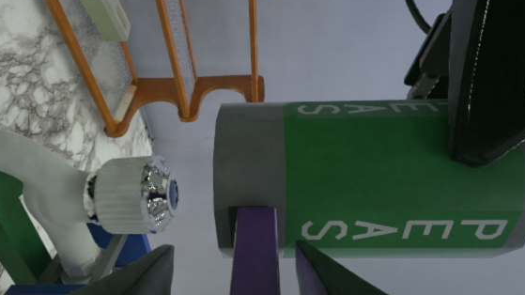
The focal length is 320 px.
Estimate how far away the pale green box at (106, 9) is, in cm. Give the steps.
True span ≈ 5.5 cm
Endpoints: (92, 18), (120, 2)
Span in pixels = sqrt((120 - 92)^2 + (18 - 2)^2) = 32 px
Distance from the camera = focal length * true span / span in pixels = 320 * 5.5 / 32 = 55.0 cm
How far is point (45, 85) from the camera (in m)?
0.450
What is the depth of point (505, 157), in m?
0.115
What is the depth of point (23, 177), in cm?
14.3
